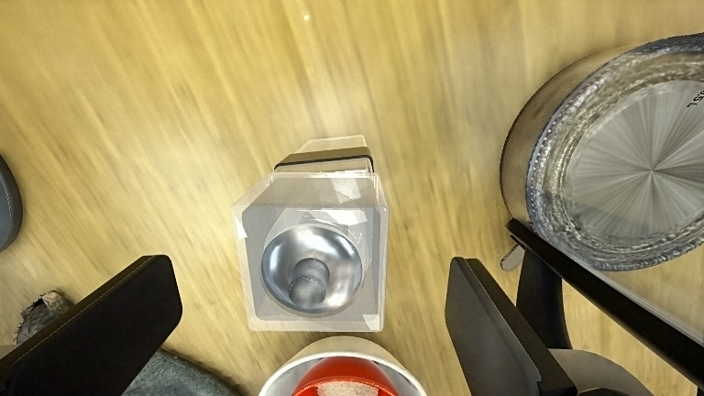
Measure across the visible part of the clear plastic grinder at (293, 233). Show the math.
Real size ≈ 4.4 cm
Edge pixels: (233, 233), (388, 233)
Apparent size = 388 - 233 = 155 px
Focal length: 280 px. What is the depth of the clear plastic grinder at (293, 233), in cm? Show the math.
Depth = focal length · real size / apparent size = 280 · 4.4 / 155 = 7.9 cm
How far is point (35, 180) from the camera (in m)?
0.24
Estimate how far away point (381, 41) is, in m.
0.20
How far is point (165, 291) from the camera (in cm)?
7.4
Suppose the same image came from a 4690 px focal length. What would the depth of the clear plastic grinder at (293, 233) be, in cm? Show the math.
Depth = focal length · real size / apparent size = 4690 · 4.4 / 155 = 133.1 cm
